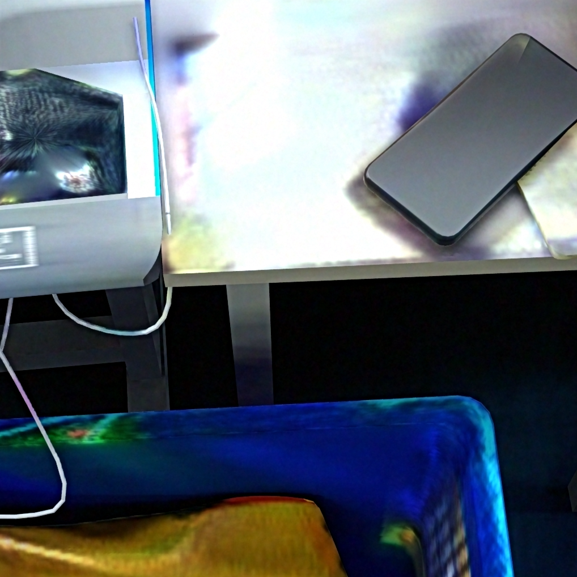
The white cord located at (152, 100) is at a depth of 33 in.
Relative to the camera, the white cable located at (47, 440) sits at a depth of 35 in.
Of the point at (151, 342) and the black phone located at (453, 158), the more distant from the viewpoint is the point at (151, 342).
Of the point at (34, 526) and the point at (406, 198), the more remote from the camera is the point at (34, 526).
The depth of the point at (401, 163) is 32 in.
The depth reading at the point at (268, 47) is 35 in.
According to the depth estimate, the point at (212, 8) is 35 in from the camera.
